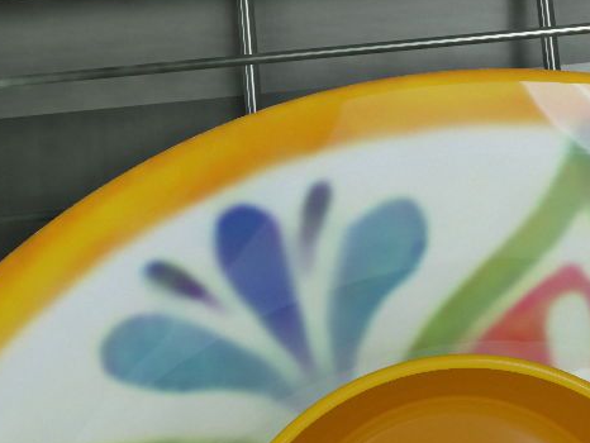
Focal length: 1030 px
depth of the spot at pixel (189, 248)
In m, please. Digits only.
0.184
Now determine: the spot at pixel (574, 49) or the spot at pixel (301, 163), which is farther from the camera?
spot at pixel (574, 49)
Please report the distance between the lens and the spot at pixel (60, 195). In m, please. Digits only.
0.229
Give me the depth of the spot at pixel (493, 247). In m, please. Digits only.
0.181
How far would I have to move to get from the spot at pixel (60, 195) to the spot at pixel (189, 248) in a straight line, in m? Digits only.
0.056
